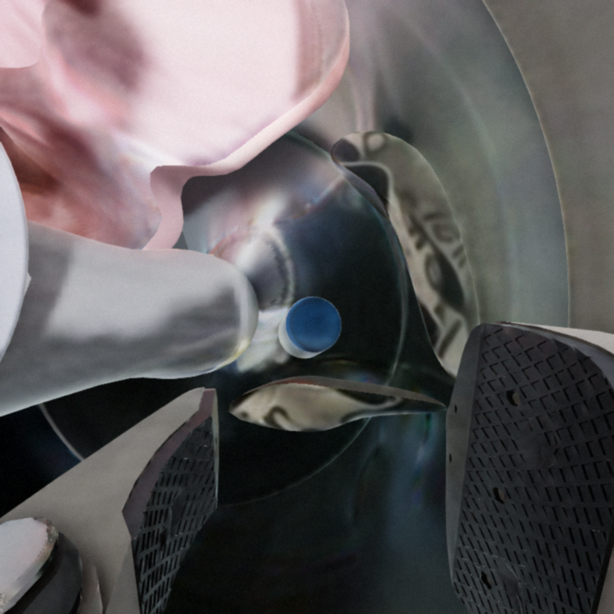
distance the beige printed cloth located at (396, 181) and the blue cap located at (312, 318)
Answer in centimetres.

approximately 9.8 centimeters

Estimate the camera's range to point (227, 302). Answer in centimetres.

approximately 19.9 centimeters

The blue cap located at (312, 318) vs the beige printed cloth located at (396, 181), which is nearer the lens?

the beige printed cloth

